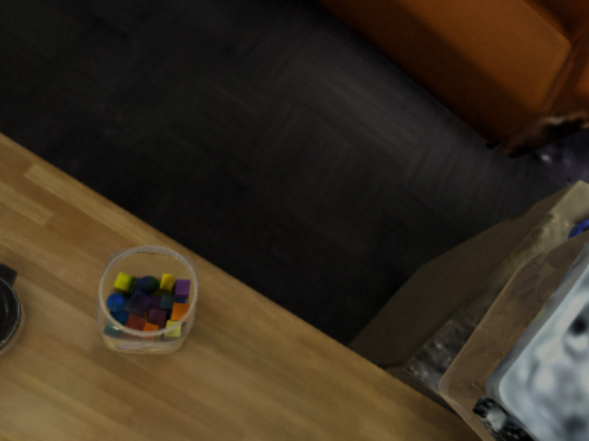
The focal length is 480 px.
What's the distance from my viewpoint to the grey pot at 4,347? About 0.68 meters
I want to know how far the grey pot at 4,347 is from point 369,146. About 1.59 meters
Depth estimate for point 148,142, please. About 1.74 meters
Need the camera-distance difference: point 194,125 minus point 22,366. About 1.09 meters
